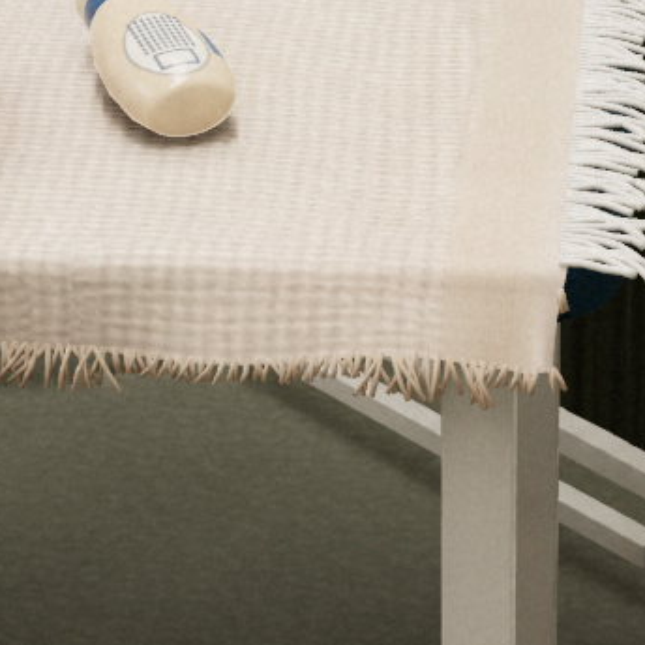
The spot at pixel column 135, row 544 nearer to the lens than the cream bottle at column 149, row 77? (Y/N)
N.
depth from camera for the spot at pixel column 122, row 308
8.4 feet.
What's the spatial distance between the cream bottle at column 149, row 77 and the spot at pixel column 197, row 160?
0.2 feet.
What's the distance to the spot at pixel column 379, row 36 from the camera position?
9.1 feet.
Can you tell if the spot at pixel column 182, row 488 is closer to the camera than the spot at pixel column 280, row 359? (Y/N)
N.
